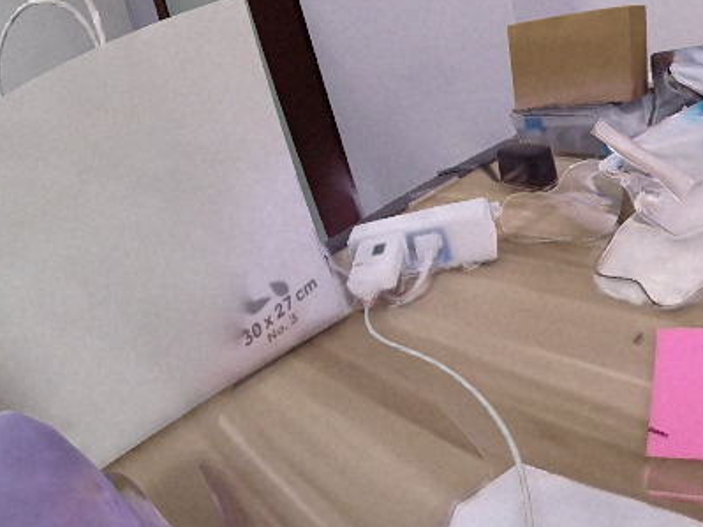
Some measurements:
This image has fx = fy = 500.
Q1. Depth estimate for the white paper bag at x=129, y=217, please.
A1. 32.9 cm

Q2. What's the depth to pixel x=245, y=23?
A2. 33.4 cm

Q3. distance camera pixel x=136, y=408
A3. 35.5 cm

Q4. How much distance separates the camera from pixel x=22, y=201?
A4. 29.0 cm

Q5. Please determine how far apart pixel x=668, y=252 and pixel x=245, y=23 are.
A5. 34.6 cm

